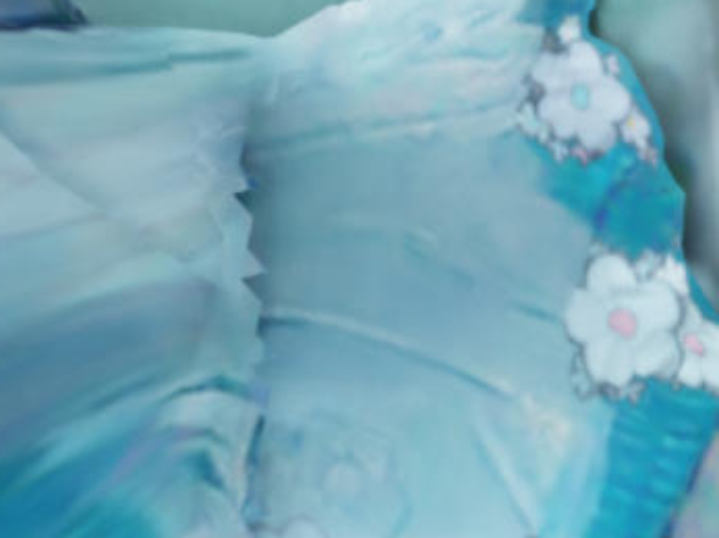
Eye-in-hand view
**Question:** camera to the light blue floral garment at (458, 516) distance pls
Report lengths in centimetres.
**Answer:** ~11.7 cm.

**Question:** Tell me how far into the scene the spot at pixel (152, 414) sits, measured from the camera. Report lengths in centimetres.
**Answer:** ~12.0 cm.

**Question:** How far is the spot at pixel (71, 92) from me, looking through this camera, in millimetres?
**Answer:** ~102 mm.

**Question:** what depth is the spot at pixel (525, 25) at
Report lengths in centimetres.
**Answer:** ~13.7 cm.

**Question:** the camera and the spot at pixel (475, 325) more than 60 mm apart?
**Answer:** Yes.

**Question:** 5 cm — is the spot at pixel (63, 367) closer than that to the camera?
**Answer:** No.

